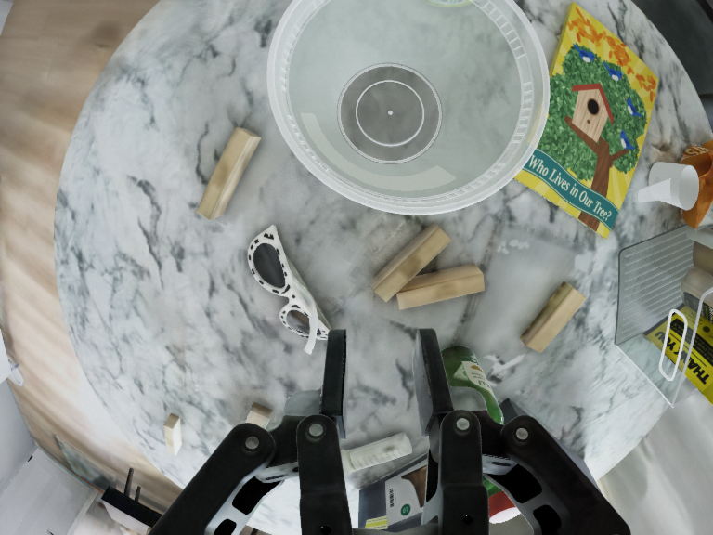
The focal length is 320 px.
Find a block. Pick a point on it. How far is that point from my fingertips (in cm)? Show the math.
Where the fingertips would meet: pixel (380, 342), depth ~ 12.5 cm
Block: pixel (429, 251), depth ~ 24.3 cm
Forward = object depth - fingertip depth = 24.3 - 12.5 = 11.8 cm
Right of the fingertips ~ 4.7 cm
Down from the fingertips ~ -4.3 cm
Distance = sqrt(forward**2 + right**2 + down**2) = sqrt(11.8**2 + 4.7**2 + (-4.3)**2) = 13.4 cm
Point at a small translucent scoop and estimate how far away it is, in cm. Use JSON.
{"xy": [666, 179], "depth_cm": 19.7}
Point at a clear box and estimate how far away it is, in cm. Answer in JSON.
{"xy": [647, 276], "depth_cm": 21.8}
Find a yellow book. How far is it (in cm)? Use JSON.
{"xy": [602, 165], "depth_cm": 22.6}
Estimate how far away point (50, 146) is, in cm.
90.5
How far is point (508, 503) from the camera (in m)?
0.143
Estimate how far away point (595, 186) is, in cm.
23.3
